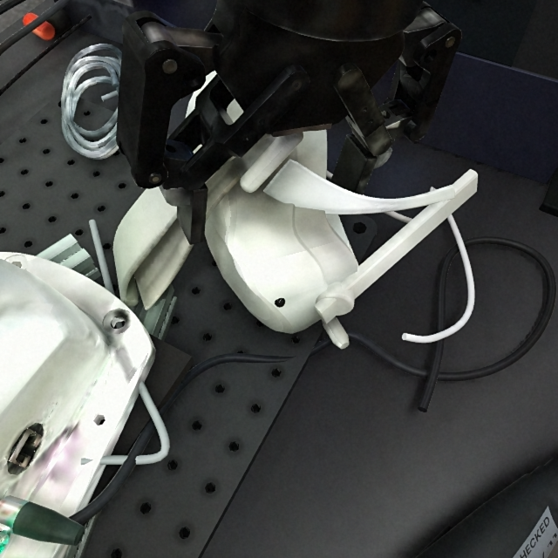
Q1. Guess how far the white vr headset seen at (307, 282) is from the lens. Reply in plain English.
A1. Its depth is about 10 in.

Q2. The surface at (458, 411) or the surface at (415, 164): which one is nearer the camera? Reply in plain English.
A2. the surface at (458, 411)

Q3. distance the surface at (533, 156) and the white vr headset seen at (307, 282)
Reply in plain English.
A3. My estimate is 10 in.

